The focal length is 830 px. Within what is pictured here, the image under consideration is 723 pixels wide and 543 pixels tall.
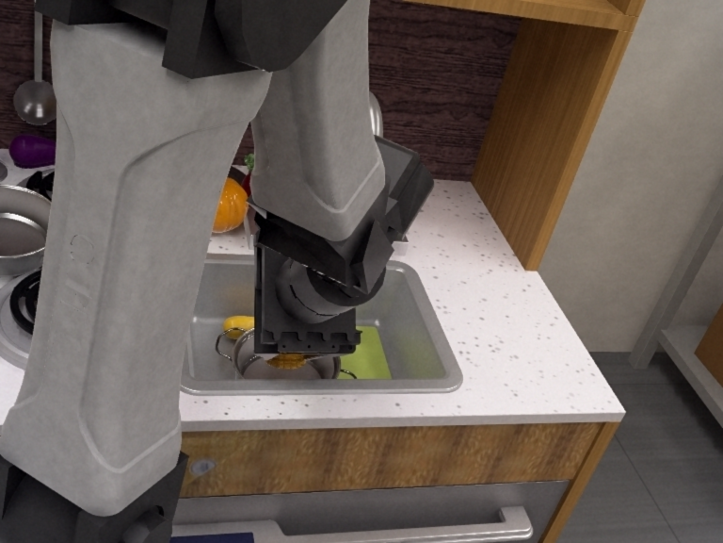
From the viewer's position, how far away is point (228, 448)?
664 mm

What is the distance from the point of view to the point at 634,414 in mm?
1625

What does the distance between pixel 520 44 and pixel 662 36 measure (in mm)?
525

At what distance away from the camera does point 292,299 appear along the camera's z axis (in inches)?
24.19

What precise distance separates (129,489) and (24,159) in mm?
591

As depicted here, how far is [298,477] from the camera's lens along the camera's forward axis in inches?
27.76

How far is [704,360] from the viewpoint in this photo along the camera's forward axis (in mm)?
1607

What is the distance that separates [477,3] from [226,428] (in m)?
0.41

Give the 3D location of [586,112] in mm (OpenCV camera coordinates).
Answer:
(215, -151, 794)

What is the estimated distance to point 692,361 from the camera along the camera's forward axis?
1616mm

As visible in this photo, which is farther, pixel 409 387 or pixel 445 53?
pixel 445 53

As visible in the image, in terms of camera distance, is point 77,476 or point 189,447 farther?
point 189,447

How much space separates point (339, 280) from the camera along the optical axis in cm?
50.6

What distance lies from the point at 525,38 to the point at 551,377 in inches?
15.16

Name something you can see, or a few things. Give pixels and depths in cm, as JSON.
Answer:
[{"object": "purple eggplant", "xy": [24, 149], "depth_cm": 84.7}, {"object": "silver ladle", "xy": [26, 97], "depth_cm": 84.9}]

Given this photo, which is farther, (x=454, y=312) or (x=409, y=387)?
(x=454, y=312)

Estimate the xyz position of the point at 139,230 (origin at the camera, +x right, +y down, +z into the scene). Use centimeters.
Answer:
(-7.9, -1.5, 29.9)

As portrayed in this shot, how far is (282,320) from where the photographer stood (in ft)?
2.14
